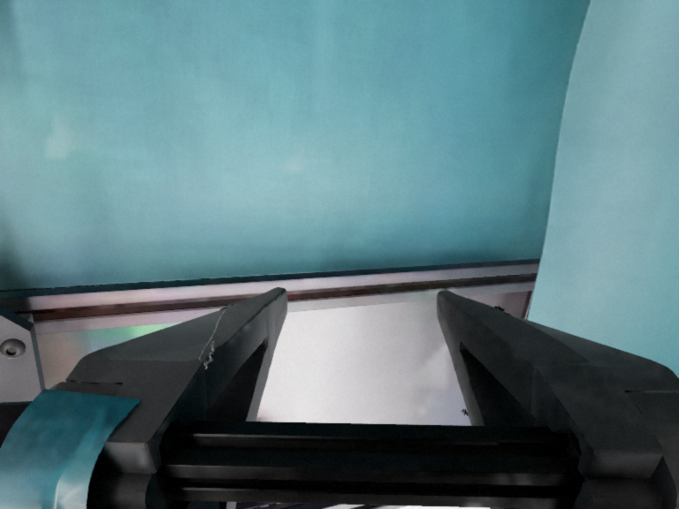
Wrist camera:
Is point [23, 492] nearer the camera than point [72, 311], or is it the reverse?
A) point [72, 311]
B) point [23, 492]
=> B) point [23, 492]
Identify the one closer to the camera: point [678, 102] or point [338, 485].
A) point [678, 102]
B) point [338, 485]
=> B) point [338, 485]
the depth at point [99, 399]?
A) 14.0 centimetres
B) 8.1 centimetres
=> B) 8.1 centimetres
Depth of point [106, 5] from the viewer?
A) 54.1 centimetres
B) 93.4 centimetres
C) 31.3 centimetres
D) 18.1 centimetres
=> D) 18.1 centimetres
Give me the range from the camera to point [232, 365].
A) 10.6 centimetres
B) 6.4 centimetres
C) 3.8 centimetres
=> A) 10.6 centimetres
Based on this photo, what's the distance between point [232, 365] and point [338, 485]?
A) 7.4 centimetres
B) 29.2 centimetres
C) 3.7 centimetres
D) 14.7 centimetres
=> C) 3.7 centimetres
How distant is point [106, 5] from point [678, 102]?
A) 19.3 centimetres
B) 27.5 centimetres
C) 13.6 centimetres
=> B) 27.5 centimetres
